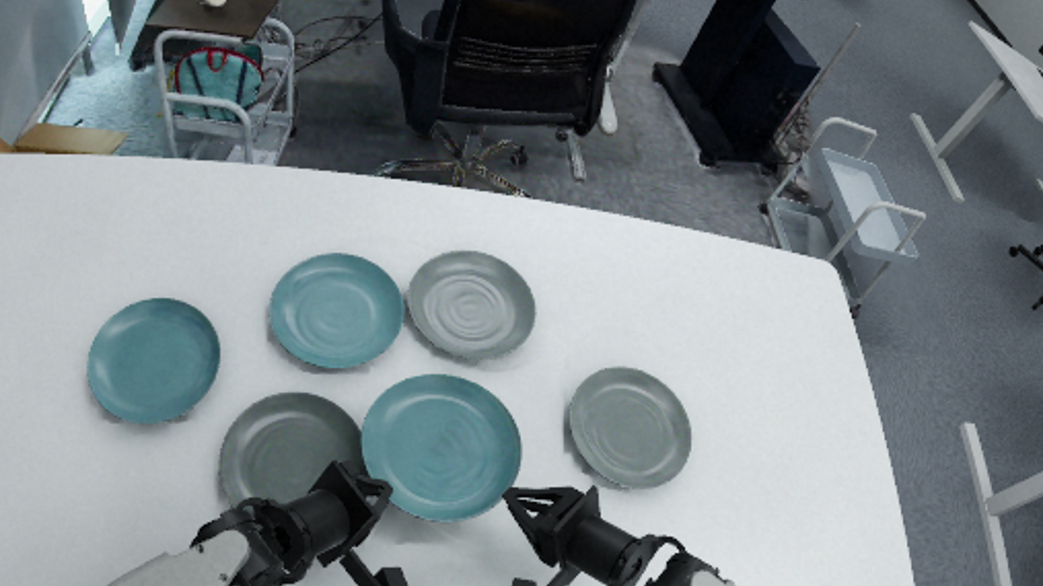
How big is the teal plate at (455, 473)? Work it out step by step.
Actual span: about 18.4 cm
Edge pixels: (362, 448), (522, 448)
Span in pixels = 522 - 362 = 160 px
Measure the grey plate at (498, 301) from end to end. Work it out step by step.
Actual span: about 18.3 cm
Edge pixels: (407, 305), (534, 305)
Span in pixels = 534 - 407 = 127 px
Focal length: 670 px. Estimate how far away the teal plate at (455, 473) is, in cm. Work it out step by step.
Distance from the camera = focal length * actual span / span in pixels = 670 * 18.4 / 160 = 77.0 cm
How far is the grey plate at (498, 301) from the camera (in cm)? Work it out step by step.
Distance from the camera = focal length * actual span / span in pixels = 670 * 18.3 / 127 = 96.5 cm
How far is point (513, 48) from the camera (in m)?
1.375
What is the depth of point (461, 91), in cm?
149.2
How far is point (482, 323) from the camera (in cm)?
93.7
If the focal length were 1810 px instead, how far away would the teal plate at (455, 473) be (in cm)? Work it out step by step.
Distance from the camera = focal length * actual span / span in pixels = 1810 * 18.4 / 160 = 208.2 cm
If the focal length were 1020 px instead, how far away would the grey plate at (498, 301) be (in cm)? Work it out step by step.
Distance from the camera = focal length * actual span / span in pixels = 1020 * 18.3 / 127 = 147.0 cm
